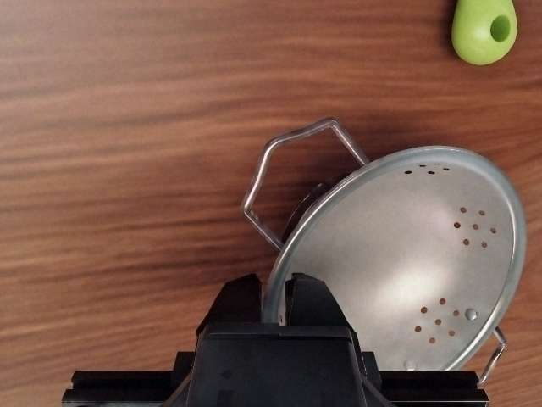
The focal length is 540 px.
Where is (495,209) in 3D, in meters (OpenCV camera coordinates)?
(0.076, 0.002, 0.180)

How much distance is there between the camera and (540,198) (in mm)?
255

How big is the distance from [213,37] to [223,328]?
10.5cm

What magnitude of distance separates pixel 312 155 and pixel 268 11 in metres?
0.05

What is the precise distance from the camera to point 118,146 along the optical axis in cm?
17.0

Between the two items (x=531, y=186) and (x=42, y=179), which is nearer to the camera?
(x=42, y=179)

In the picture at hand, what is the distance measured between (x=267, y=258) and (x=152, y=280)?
0.145 ft

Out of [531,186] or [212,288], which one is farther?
[531,186]

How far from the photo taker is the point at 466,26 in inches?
7.27

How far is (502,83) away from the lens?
0.723ft

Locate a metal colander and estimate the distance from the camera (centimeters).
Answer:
(384, 284), 20.6 centimeters

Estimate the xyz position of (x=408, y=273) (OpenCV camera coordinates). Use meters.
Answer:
(0.053, 0.027, 0.206)

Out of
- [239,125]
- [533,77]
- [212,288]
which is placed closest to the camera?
[239,125]

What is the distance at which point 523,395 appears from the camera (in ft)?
1.03

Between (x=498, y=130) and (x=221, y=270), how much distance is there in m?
0.13

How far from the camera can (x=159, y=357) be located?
0.21 meters

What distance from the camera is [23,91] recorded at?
154mm

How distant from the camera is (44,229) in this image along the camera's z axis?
0.562 feet
